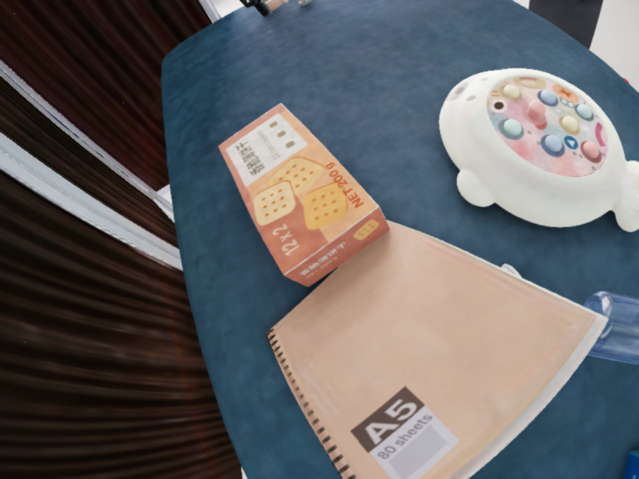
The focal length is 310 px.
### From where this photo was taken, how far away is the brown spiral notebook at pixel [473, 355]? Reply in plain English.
Close to 15.9 cm.

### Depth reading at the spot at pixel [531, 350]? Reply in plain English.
13.8 cm from the camera.

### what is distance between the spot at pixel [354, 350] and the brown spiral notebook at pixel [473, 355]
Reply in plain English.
Estimated: 8.5 cm.

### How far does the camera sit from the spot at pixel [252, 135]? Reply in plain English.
Around 33.1 cm.

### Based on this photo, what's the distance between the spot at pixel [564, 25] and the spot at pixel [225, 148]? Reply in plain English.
It's about 80.4 cm.

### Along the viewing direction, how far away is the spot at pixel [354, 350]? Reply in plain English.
Maybe 21.2 cm.

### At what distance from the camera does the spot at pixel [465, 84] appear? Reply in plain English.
Approximately 30.0 cm.

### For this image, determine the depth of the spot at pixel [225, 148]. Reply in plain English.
Looks like 33.7 cm.

